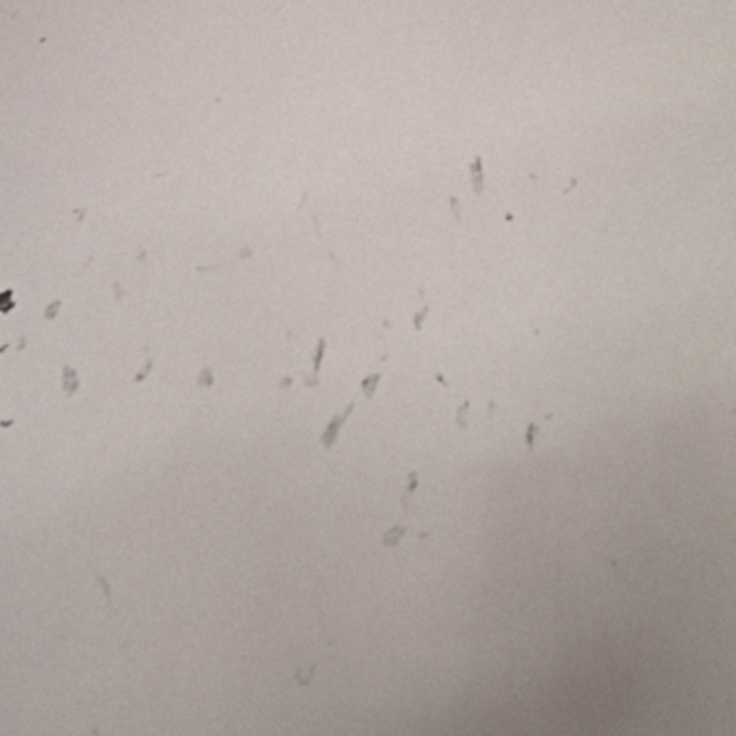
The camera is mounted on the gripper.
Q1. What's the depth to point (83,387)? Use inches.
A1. 10.9 inches

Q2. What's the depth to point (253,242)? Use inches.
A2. 11.8 inches

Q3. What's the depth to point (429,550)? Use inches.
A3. 9.4 inches

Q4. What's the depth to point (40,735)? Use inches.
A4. 8.9 inches

